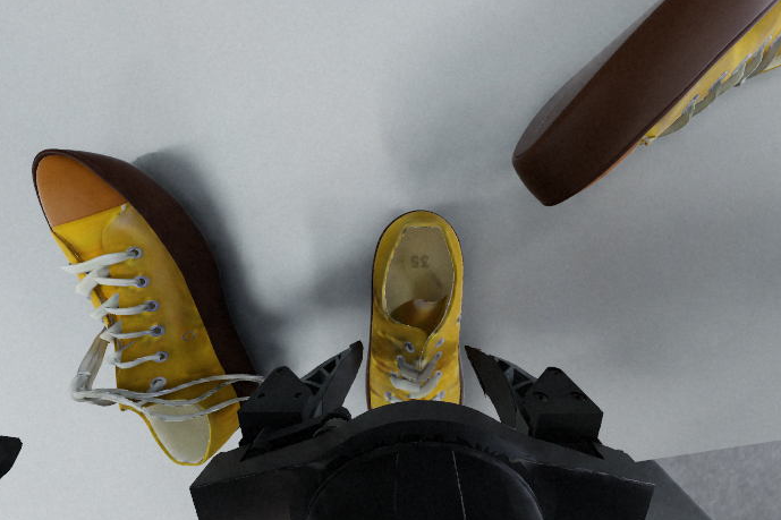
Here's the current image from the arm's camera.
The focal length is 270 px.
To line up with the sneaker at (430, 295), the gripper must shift right.
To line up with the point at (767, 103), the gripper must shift right.
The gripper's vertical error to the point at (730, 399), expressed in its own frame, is 0.070 m down.
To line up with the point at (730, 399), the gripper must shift right.
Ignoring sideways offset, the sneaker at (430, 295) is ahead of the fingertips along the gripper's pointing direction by 0.023 m.
